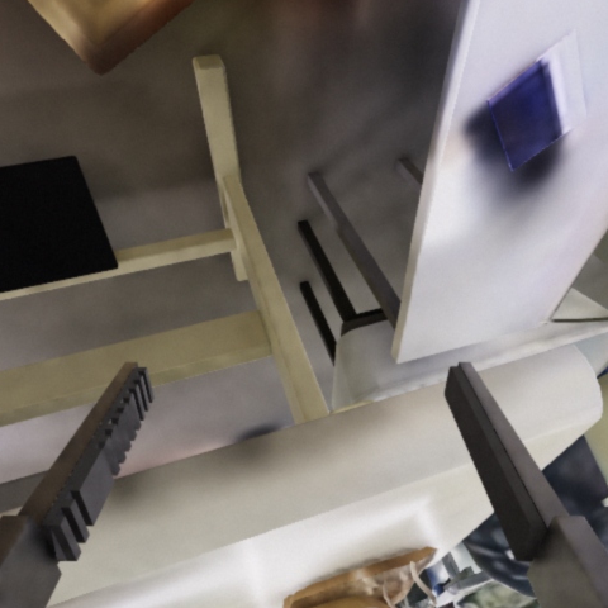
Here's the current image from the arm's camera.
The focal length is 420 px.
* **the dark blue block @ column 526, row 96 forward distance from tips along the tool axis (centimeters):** 33.2
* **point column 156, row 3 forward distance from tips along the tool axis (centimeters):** 39.3
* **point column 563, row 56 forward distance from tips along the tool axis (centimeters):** 32.8
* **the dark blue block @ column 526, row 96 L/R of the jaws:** right
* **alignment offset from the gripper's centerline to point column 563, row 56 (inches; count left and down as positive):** -8.8, -3.8
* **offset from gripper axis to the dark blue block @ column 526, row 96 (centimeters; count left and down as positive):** -20.2, -6.6
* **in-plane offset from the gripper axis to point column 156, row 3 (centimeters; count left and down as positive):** 13.9, -14.1
